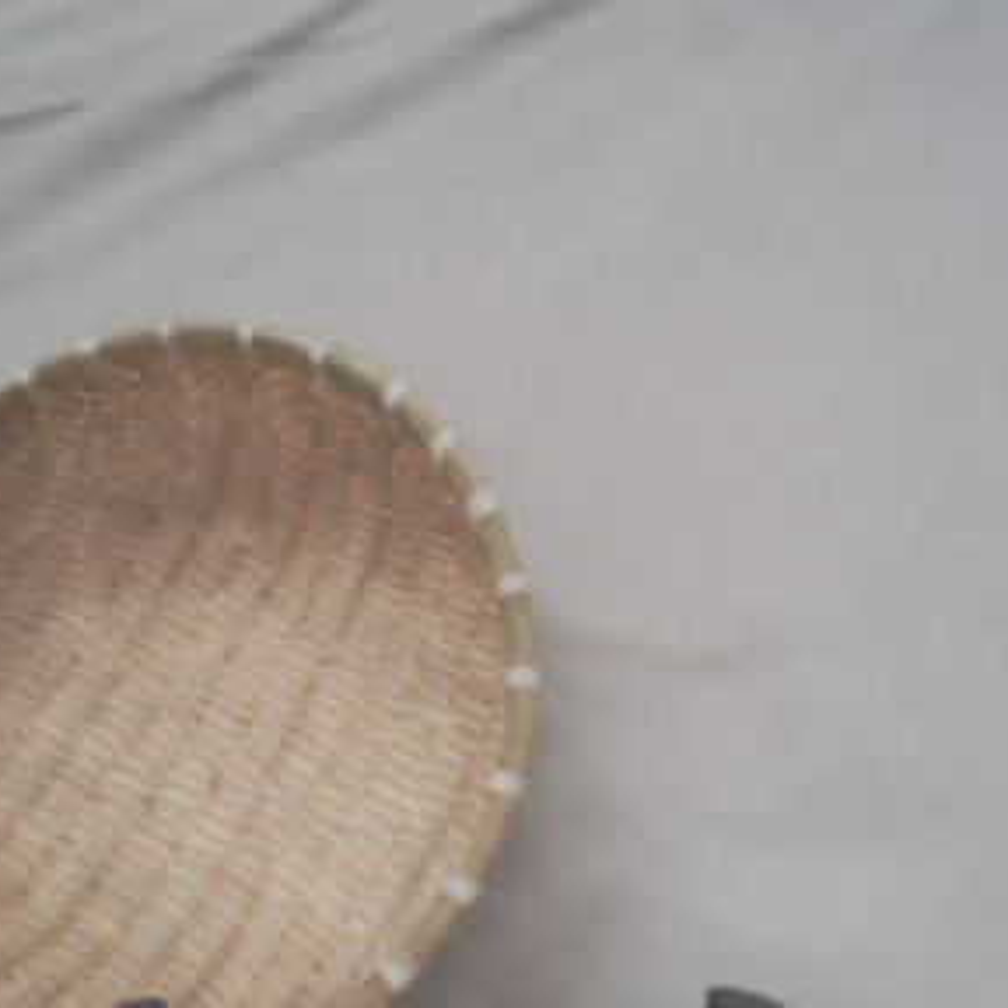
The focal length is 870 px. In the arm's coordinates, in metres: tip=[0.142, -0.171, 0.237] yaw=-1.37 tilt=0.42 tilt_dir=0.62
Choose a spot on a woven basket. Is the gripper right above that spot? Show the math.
Woven basket: pixel (278, 365)
Going straight down, the gripper lands at: (568, 902)
Offset right in the picture ≈ -0.100 m
Offset up in the picture ≈ 0.202 m
Picture right, in the arm's axes = (cos(yaw), sin(yaw)) = (cos(-1.37), sin(-1.37)) = (0.199, -0.980)
Picture up, in the arm's axes = (-sin(yaw), cos(yaw)) = (0.980, 0.199)
Move = offset right × picture right + offset up × picture up = -0.100 × (0.199, -0.980) + 0.202 × (0.980, 0.199) = (0.178, 0.138) m
Target = tip + move = (0.142, -0.171) + (0.178, 0.138) = (0.320, -0.033) m
Distance to move = √(0.178² + 0.138²) = 0.225 m
Lined up (within 0.02 m)? 0.225 ≥ 0.02, so no
